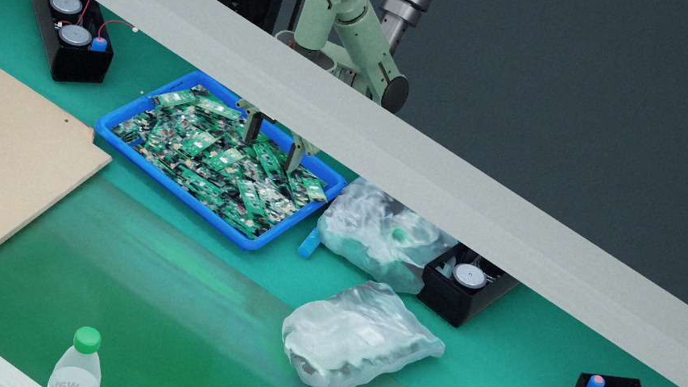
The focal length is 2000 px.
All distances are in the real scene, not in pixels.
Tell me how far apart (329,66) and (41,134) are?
488mm

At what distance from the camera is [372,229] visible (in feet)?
9.999

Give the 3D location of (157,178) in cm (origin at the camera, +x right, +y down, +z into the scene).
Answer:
(-28.2, -2.3, 302.4)

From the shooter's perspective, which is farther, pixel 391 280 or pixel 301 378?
pixel 391 280

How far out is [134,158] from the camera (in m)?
3.040

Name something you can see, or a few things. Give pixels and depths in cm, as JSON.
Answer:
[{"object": "plastic bag", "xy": [363, 325], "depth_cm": 286.9}, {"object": "green circuit board", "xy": [226, 157], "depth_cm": 310.5}, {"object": "black speaker housing", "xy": [76, 19], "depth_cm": 326.3}, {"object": "blue tray", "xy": [118, 116], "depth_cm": 310.3}]

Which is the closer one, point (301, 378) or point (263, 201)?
point (301, 378)

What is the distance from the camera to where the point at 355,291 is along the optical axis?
9.602 ft

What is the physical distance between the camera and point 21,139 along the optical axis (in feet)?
9.897

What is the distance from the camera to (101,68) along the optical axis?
316.8cm

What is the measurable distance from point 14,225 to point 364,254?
522 millimetres

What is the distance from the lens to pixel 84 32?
10.518ft

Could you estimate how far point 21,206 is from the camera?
2.910 m

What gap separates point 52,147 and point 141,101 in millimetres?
184

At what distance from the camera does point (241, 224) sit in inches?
118.48

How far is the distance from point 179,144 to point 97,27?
0.891 feet

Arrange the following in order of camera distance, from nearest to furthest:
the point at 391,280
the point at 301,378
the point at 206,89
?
1. the point at 301,378
2. the point at 391,280
3. the point at 206,89

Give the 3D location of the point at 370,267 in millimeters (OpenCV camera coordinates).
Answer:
(40, 111, 3007)
